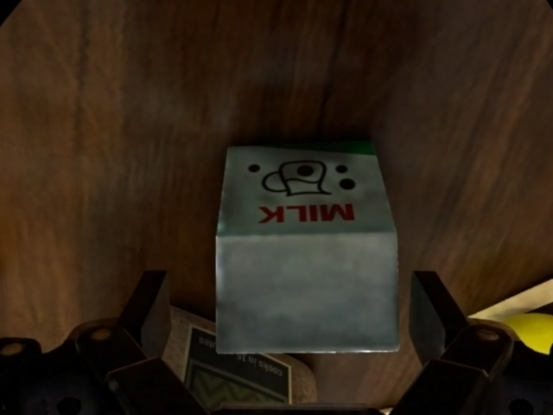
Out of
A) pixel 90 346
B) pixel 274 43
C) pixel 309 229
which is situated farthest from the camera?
pixel 274 43

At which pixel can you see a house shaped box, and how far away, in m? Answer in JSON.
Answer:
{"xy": [304, 226], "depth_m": 0.172}

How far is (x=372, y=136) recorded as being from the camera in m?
0.211

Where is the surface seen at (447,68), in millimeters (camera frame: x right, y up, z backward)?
(56, 46, -196)

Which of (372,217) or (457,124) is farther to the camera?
(457,124)

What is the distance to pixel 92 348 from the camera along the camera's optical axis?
0.129m

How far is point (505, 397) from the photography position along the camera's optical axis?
133 mm

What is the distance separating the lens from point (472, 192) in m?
0.226

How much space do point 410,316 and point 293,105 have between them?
3.15 inches

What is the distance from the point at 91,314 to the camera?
26.6 cm

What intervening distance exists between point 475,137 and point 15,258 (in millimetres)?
188

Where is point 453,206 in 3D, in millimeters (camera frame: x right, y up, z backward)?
(68, 1, -229)

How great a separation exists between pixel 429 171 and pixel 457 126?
20 mm

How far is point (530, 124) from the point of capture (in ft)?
0.682

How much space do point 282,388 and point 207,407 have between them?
4.1 centimetres

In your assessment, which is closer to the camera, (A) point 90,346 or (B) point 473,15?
(A) point 90,346

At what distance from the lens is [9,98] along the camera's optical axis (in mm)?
203

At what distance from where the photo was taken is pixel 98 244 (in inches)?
9.52
